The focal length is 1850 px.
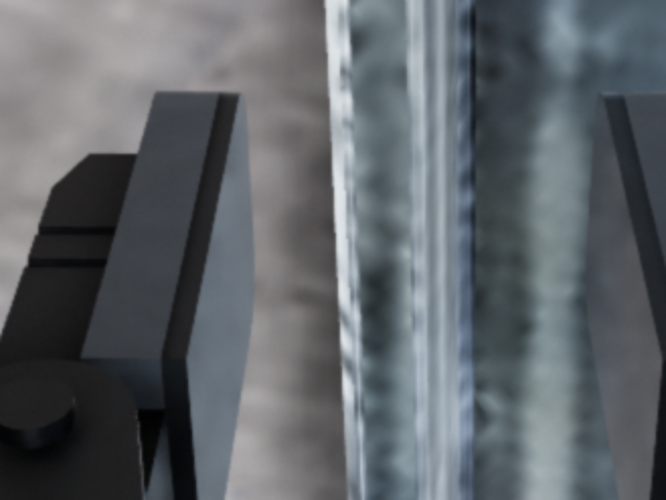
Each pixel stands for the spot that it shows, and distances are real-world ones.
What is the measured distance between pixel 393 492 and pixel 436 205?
31mm

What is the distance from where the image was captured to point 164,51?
17.6 cm

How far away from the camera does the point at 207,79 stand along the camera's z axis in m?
0.18

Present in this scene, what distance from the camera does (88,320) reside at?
0.13 metres

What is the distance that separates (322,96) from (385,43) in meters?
0.02

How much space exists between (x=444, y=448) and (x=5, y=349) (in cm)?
8.7

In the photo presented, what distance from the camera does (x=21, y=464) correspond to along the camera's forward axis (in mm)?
106

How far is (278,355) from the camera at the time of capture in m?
0.20

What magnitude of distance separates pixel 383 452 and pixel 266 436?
0.074 feet

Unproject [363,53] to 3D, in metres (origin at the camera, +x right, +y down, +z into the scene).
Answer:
(0.003, -0.017, 0.161)

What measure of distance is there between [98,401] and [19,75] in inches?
2.65

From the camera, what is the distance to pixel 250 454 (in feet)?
0.68

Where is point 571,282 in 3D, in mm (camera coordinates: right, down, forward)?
(27, 4, 209)

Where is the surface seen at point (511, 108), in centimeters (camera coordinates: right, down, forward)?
(1.9, -1.5, 19.3)

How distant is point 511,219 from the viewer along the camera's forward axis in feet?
0.66

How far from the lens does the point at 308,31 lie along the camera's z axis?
180 mm

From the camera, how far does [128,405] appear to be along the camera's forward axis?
110mm
